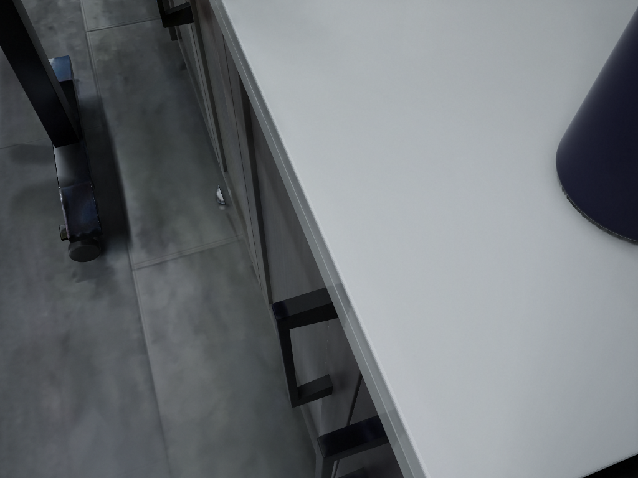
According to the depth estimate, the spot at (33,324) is 1145 millimetres from the camera.
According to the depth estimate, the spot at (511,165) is 295 millimetres from the camera.
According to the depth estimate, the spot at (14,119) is 1474 millimetres from the camera.
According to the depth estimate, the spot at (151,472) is 990 millimetres from the camera.
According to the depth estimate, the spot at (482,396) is 225 millimetres from the camera.
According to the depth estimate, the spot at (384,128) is 309 millimetres from the camera.
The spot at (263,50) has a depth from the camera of 344 millimetres.
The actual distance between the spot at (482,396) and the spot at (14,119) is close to 1598 millimetres.
